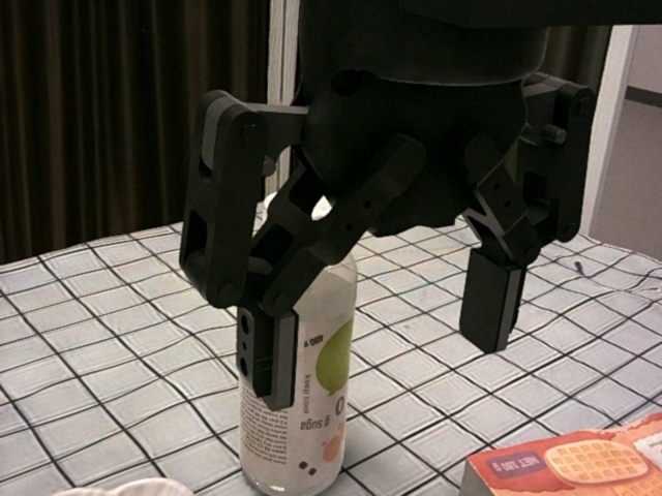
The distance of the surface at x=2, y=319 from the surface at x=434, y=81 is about 54cm.
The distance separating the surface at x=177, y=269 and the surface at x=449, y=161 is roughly 53cm.
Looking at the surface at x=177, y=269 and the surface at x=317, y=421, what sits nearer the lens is the surface at x=317, y=421.
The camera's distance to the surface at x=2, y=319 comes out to 65cm.
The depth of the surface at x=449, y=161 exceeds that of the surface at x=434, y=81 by 4cm.
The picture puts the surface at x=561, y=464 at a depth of 46cm.
